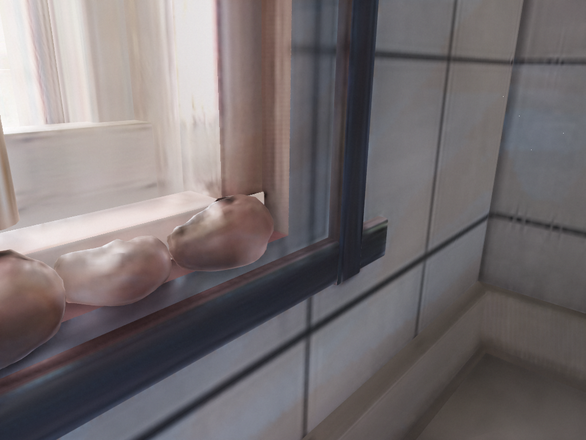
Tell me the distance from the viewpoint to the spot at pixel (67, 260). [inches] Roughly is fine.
Roughly 6 inches from the viewpoint.
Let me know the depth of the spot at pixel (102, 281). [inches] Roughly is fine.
Approximately 6 inches.
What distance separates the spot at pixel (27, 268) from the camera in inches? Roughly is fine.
Roughly 5 inches from the viewpoint.
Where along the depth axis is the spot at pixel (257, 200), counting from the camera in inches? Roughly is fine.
It's about 7 inches away.
